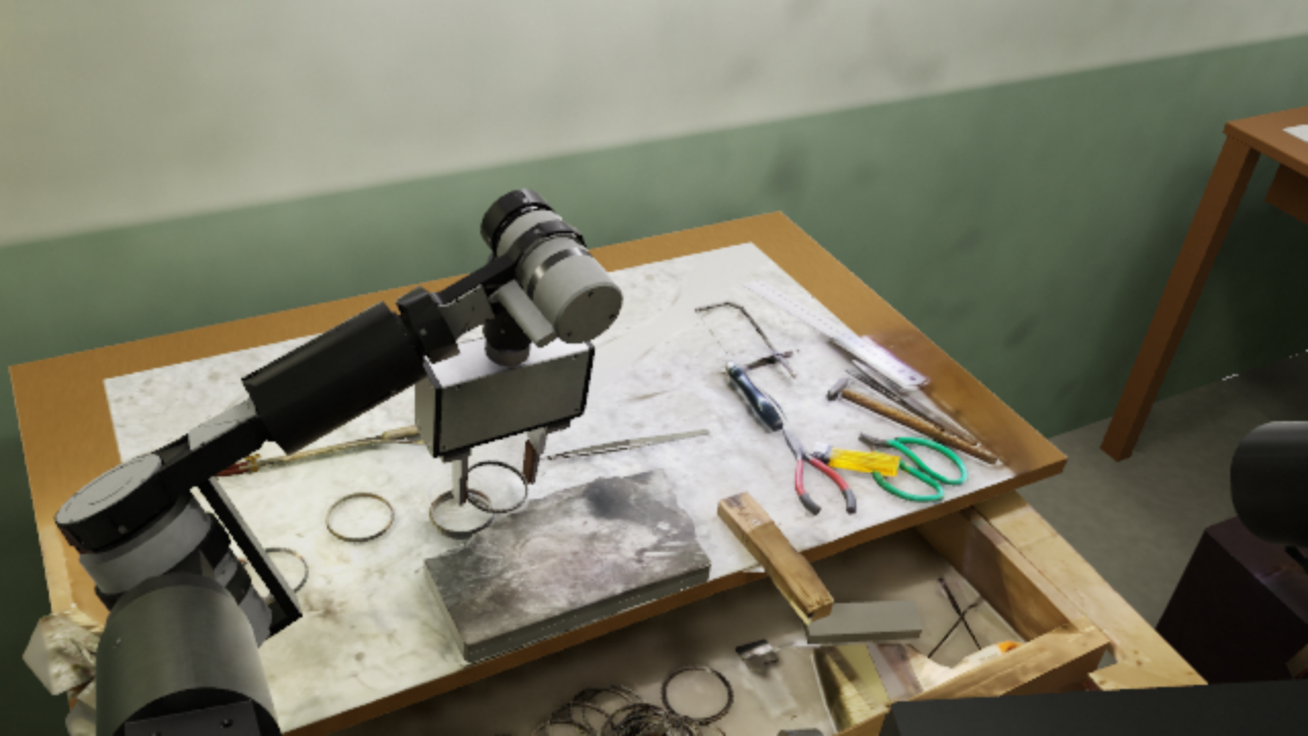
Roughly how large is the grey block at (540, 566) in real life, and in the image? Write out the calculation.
Actual size ≈ 25.6 cm
Edges: (437, 602), (690, 515)
Apparent size = √((690 - 437)² + (602 - 515)²) = 268 px
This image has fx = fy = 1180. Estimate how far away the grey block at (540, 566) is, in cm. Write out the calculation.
Depth = focal length × actual size / apparent size = 1180 × 25.6 / 268 = 112.7 cm
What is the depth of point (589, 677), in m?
1.18
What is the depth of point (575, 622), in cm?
104.1
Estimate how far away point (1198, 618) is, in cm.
189.6
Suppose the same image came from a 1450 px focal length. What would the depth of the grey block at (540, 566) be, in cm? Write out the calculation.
Depth = focal length × actual size / apparent size = 1450 × 25.6 / 268 = 138.5 cm
